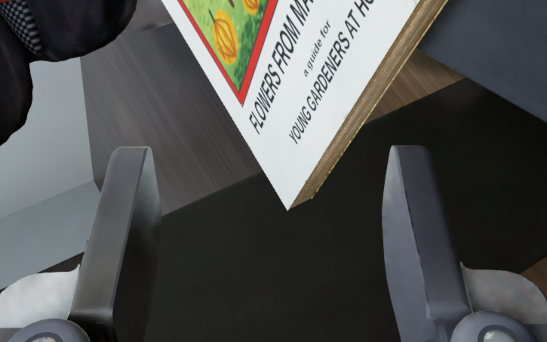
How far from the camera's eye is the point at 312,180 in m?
0.189

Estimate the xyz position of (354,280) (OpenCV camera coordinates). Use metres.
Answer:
(0.053, 0.072, 0.431)

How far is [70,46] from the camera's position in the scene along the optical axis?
0.681 meters

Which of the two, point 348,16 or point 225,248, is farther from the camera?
point 225,248

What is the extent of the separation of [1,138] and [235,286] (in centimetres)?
44.4

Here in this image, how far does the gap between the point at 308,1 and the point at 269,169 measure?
0.234 ft

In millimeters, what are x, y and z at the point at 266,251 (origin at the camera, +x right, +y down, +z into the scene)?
(-4, 53, 429)

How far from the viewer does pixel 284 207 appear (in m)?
0.446

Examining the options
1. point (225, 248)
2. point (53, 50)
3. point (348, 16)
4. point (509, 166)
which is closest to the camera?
point (348, 16)

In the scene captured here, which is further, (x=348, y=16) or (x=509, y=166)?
(x=509, y=166)

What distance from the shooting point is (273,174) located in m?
0.204

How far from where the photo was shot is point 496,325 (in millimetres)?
88

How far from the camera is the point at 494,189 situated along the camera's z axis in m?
0.485

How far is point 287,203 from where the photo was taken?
204mm

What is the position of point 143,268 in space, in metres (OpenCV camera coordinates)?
(-0.023, 0.017, 0.114)

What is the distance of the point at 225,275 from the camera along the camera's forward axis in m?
0.417

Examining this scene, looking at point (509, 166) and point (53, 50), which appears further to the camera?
point (53, 50)

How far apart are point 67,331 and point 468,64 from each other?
85 mm

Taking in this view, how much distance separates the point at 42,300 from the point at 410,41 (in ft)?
0.275

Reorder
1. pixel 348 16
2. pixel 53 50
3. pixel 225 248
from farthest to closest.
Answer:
1. pixel 53 50
2. pixel 225 248
3. pixel 348 16

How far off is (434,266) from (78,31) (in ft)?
2.065

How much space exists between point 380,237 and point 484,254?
76mm

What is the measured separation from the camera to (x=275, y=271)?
0.424 meters
